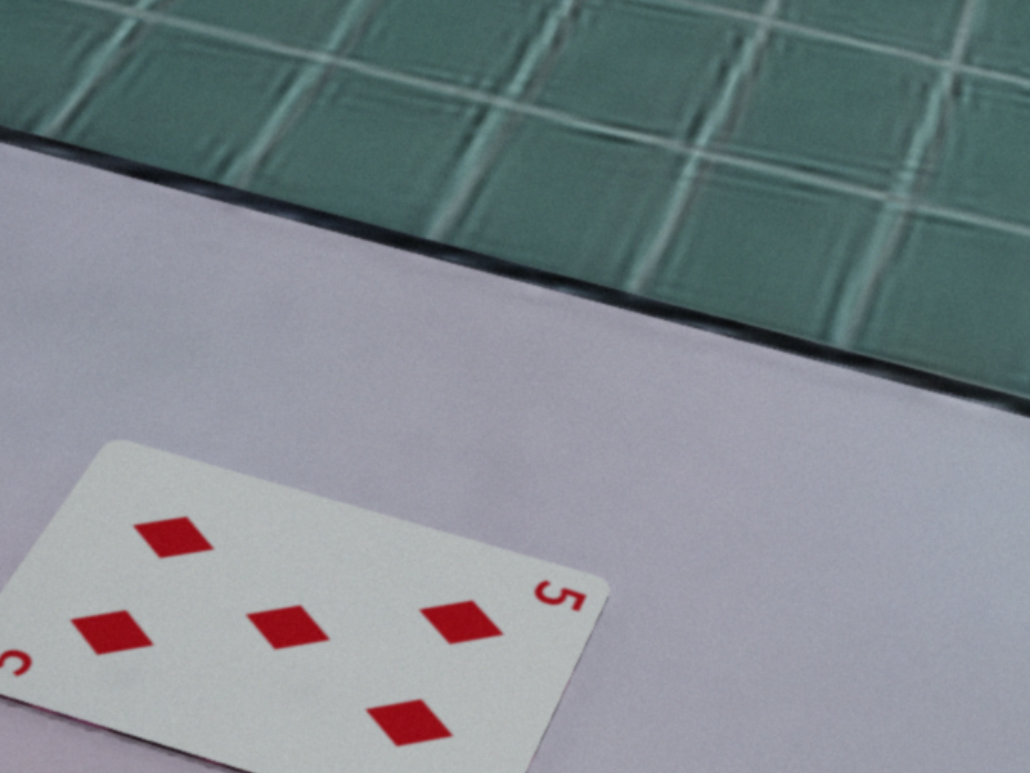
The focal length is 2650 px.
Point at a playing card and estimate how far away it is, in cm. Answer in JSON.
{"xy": [351, 706], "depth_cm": 39.2}
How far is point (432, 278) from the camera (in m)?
0.47
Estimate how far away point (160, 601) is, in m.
0.40
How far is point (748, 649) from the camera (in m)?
0.41
